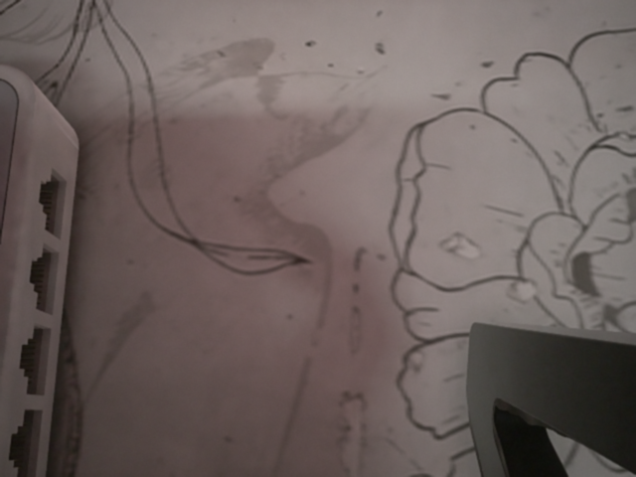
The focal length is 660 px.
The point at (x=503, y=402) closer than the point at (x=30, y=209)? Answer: Yes.
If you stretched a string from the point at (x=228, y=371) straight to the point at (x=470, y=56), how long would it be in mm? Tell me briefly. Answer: Just about 82 mm.
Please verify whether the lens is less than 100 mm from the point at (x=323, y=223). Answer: No.
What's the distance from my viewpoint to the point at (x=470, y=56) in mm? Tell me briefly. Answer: Maybe 139 mm.
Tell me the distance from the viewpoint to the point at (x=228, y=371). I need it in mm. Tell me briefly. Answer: 123 mm or so.
